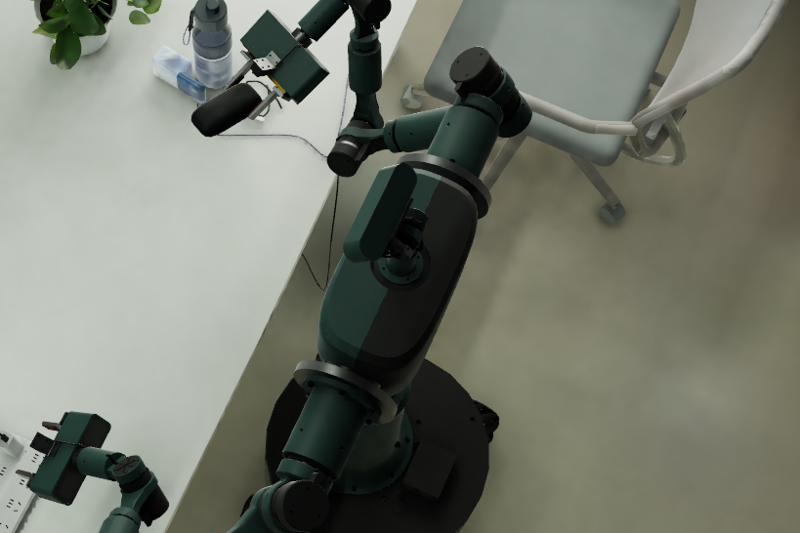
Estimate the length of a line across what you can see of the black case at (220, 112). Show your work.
Physical size ≈ 12.8 cm
Edge pixels: (196, 127), (256, 91)
Size in the image = sqrt((256 - 196)^2 + (127 - 91)^2) = 70 px
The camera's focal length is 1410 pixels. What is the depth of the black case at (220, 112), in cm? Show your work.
Distance = focal length * physical size / size in the image = 1410 * 12.8 / 70 = 257.8 cm
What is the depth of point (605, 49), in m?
3.219
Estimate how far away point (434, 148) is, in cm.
225.8
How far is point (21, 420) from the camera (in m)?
2.581
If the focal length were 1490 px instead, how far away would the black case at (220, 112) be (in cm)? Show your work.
Distance = focal length * physical size / size in the image = 1490 * 12.8 / 70 = 272.5 cm
